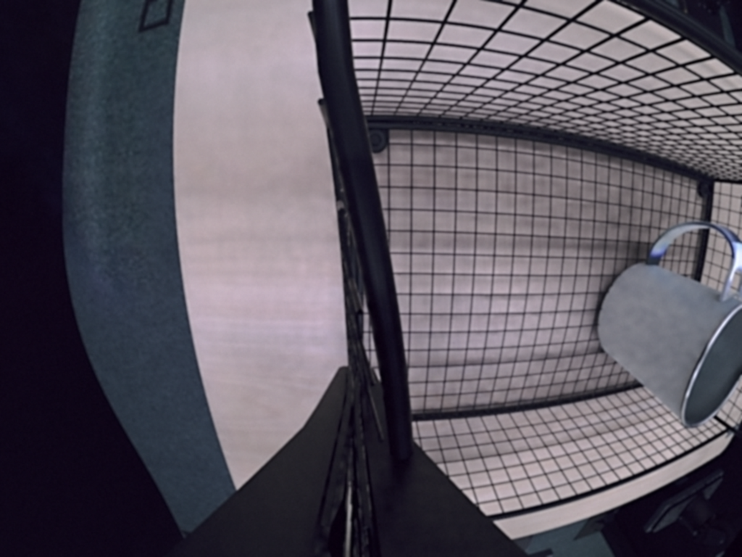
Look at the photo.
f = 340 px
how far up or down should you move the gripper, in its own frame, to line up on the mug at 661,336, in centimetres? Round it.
It's 3 cm down in the gripper's frame.

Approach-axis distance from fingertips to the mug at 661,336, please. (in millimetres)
37 mm in the pointing direction.

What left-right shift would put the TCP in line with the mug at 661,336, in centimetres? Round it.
Estimate: 18 cm right.

